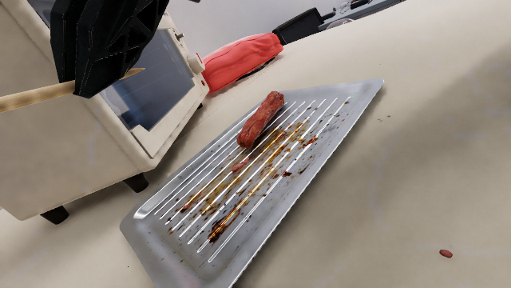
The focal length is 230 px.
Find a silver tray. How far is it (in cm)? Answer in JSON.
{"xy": [217, 234], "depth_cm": 13.2}
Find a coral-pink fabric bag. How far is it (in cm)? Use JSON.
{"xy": [251, 54], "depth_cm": 50.5}
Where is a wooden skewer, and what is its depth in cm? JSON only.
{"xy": [41, 94], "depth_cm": 9.0}
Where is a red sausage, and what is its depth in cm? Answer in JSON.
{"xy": [268, 110], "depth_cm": 22.9}
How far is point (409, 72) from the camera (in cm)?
20.3
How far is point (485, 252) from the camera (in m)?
0.074
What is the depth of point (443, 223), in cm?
8.7
